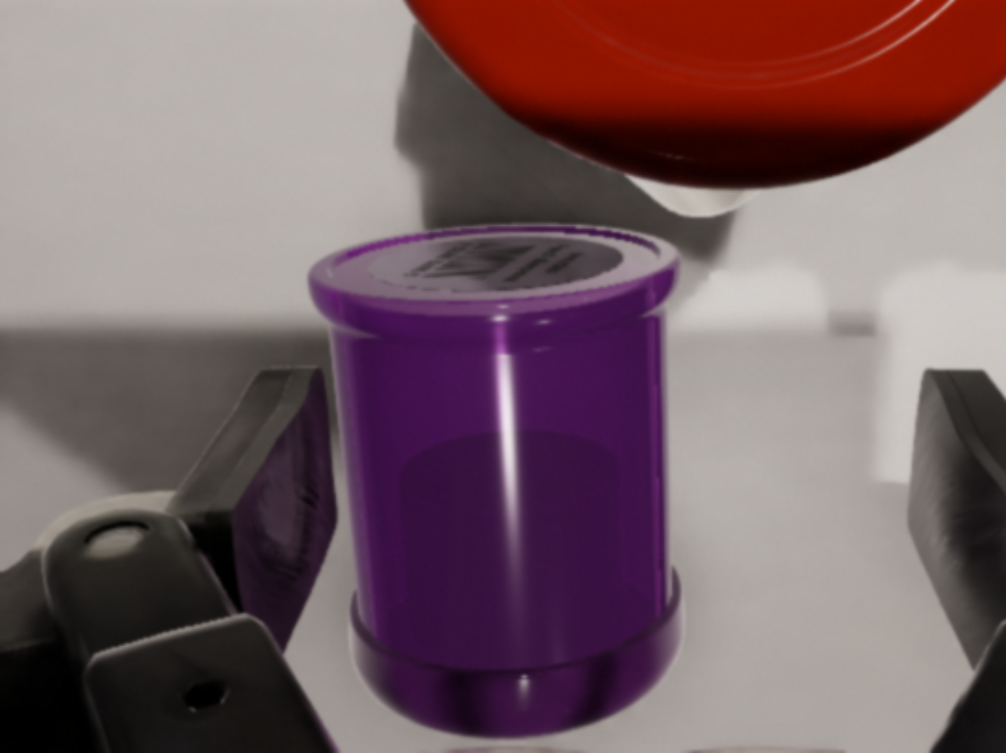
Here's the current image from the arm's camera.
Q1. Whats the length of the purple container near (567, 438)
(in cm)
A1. 6.0

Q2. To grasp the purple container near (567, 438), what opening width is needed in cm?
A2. 4.0

